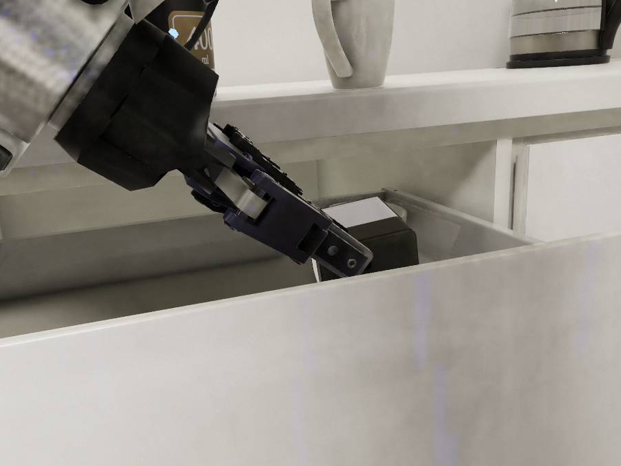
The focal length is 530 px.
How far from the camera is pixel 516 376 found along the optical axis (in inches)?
9.85

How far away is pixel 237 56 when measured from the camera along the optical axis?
0.95 metres

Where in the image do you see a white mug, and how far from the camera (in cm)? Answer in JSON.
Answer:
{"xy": [368, 21], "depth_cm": 44.4}

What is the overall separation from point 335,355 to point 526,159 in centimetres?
37.7

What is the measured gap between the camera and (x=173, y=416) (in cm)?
19.8

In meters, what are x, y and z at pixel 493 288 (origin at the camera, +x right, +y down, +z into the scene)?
(0.079, 0.024, 0.233)

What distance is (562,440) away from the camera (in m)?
0.27

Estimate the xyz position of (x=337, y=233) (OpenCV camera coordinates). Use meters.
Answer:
(0.015, 0.000, 0.294)

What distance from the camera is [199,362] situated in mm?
196

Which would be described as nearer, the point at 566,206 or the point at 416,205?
the point at 566,206

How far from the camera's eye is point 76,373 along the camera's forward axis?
0.18 m

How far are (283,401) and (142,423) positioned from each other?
2.11 inches

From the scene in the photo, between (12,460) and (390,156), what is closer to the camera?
(12,460)

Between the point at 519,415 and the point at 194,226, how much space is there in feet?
1.49

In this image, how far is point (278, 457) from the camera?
0.22 metres

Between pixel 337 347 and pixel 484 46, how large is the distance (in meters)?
1.05

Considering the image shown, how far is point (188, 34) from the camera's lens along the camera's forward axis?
0.42 metres

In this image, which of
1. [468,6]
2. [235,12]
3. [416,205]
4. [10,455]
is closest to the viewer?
[10,455]
